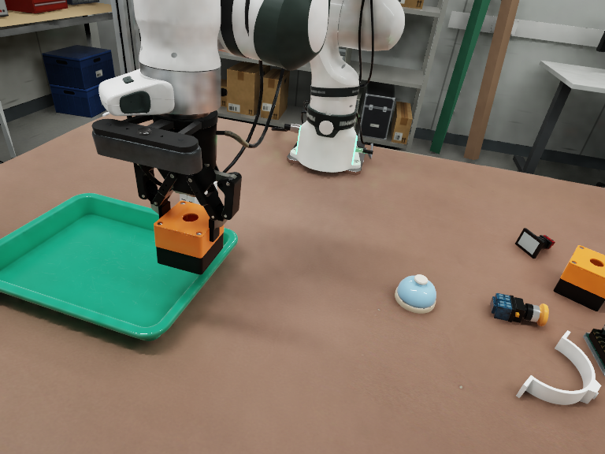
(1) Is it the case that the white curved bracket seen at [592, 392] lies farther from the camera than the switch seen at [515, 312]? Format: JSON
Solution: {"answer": false}
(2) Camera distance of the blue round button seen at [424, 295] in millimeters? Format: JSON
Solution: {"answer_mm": 637}
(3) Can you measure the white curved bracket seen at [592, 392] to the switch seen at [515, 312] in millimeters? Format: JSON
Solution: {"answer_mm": 144}
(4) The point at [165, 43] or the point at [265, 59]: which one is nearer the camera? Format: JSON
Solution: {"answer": "point at [165, 43]"}
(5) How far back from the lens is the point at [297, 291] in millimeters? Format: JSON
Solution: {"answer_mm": 664}
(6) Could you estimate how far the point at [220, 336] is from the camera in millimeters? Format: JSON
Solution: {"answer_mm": 572}
